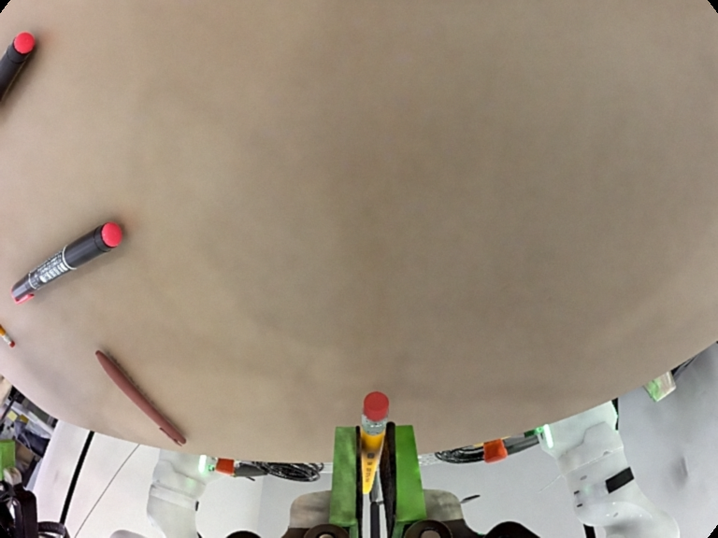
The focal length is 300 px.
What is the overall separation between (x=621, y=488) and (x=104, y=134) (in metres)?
0.608

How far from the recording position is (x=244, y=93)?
0.203ft

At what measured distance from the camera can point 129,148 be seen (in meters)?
0.067

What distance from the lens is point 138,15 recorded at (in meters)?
0.043

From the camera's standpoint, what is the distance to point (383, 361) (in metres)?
0.130

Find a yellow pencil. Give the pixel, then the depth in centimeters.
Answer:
(372, 430), 7.9 centimeters

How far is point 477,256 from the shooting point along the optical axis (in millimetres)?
93

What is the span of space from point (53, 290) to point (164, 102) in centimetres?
13.4

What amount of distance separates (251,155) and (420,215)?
49mm

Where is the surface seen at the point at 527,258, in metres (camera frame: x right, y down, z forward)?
(0.058, -0.004, 0.094)

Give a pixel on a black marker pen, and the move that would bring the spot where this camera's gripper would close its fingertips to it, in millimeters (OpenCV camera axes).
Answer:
(94, 246), offset (-95, -72, -20)

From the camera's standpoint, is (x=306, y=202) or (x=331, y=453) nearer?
(x=306, y=202)

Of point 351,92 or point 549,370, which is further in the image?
point 549,370

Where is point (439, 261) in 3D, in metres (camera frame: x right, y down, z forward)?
(0.026, -0.003, 0.095)

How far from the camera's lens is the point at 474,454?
61.5 cm

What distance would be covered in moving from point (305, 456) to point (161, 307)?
194 mm

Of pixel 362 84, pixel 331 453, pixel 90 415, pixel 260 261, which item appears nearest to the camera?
pixel 362 84

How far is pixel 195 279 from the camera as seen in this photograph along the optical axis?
0.326 ft

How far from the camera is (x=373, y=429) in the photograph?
7.8cm
